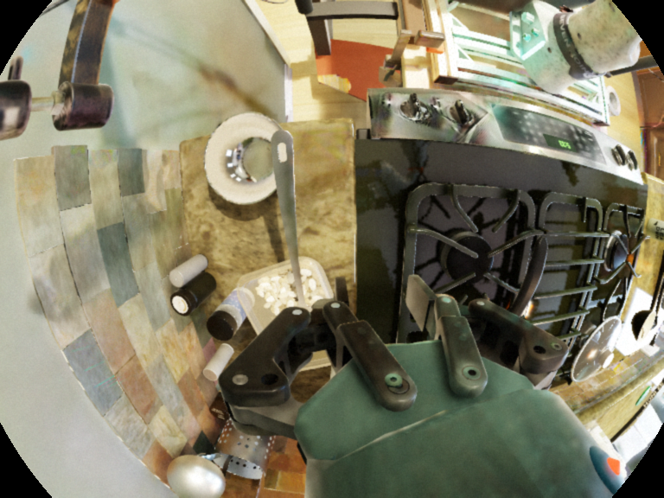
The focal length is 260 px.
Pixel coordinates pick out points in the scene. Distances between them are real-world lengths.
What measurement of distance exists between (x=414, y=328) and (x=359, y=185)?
240 millimetres

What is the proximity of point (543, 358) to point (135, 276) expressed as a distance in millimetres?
401

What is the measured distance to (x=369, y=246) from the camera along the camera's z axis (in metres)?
0.388

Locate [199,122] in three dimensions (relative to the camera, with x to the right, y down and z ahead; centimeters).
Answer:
(-26.4, -25.2, 42.5)

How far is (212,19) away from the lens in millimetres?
378

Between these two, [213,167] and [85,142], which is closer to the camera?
[85,142]

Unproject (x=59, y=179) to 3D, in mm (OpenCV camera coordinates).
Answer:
(-274, -70, 147)

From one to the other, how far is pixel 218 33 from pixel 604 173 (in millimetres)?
920

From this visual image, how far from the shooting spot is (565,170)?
0.319 metres

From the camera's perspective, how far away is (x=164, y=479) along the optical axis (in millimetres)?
223

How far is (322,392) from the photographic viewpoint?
2.82 inches

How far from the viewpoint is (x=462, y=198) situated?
0.355 metres

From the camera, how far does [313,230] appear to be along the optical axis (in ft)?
1.276

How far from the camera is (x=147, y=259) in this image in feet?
0.982

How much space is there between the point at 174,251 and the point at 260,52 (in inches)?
30.44

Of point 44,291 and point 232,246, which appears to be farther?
point 232,246

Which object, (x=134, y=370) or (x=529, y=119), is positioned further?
(x=529, y=119)
